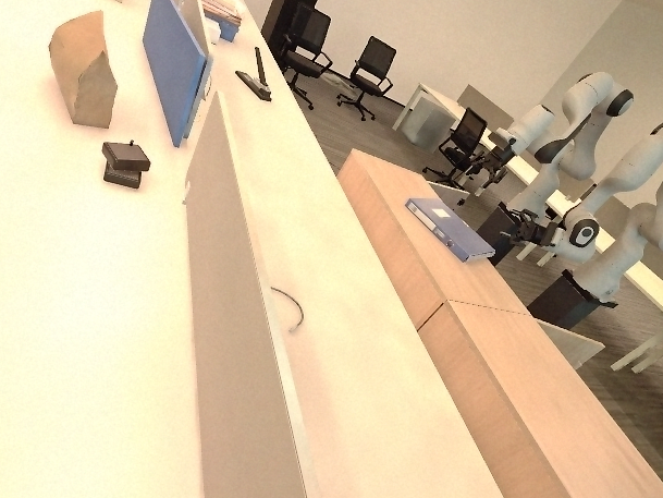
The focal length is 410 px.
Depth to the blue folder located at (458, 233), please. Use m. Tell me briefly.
1.6 metres, roughly.
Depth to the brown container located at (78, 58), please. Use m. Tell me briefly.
1.2 metres, roughly.
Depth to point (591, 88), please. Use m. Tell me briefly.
1.6 metres, roughly.
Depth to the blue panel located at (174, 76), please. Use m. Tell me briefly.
1.5 metres, roughly.
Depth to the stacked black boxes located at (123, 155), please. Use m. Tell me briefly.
1.1 metres, roughly.
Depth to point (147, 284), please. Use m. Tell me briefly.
0.9 metres, roughly.
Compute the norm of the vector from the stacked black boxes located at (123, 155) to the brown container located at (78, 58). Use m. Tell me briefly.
About 0.3 metres apart.
